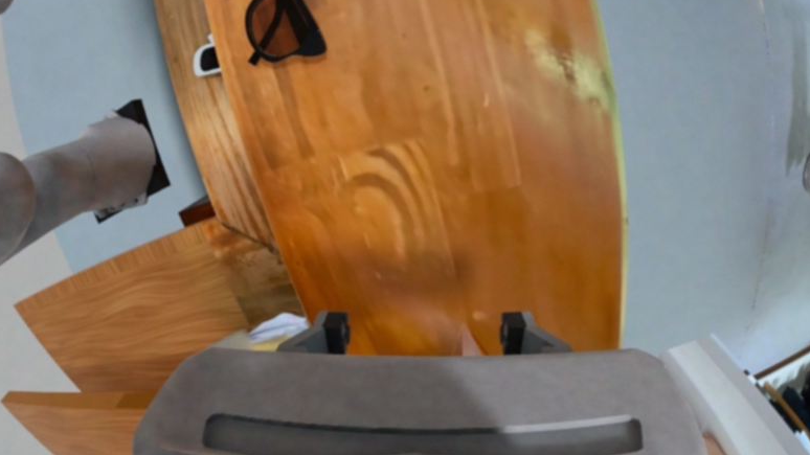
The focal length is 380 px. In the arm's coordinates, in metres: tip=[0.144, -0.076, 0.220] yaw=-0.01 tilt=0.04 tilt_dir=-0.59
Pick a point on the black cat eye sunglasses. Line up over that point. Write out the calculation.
Black cat eye sunglasses: at (280, 26)
Spot straight below the gripper: (420, 214)
Error right in the picture ≈ -0.110 m
Error up in the picture ≈ 0.175 m
Picture right, in the arm's axes = (cos(yaw), sin(yaw)) = (cos(-0.01), sin(-0.01)) = (1.000, -0.010)
Picture up, in the arm's axes = (-sin(yaw), cos(yaw)) = (0.010, 1.000)
Move = error right · picture right + error up · picture up = -0.110 · (1.000, -0.010) + 0.175 · (0.010, 1.000) = (-0.108, 0.176) m
Goal = tip + move = (0.144, -0.076) + (-0.108, 0.176) = (0.036, 0.100) m
Length of the move = √((-0.108)² + 0.176²) = 0.206 m
Lined up before the move (within 0.02 m)? 0.206 ≥ 0.02, so no
